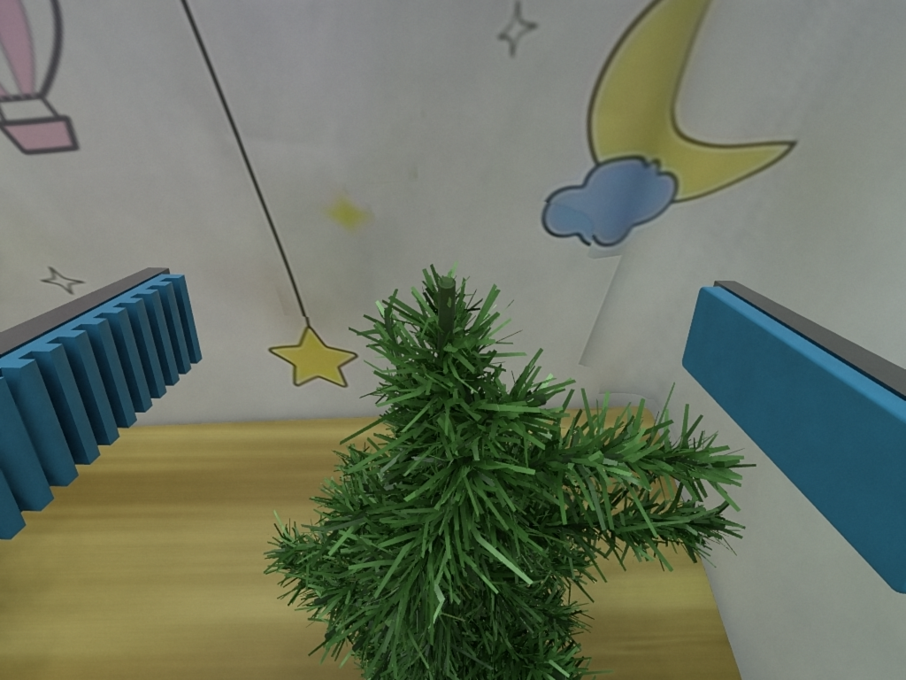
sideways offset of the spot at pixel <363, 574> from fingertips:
left 0.025 m
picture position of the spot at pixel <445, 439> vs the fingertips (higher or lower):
lower
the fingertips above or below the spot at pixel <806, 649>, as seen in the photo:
above
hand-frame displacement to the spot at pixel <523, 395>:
right 0.018 m, down 0.024 m, forward 0.014 m
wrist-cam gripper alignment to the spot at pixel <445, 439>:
right 0.000 m, down 0.034 m
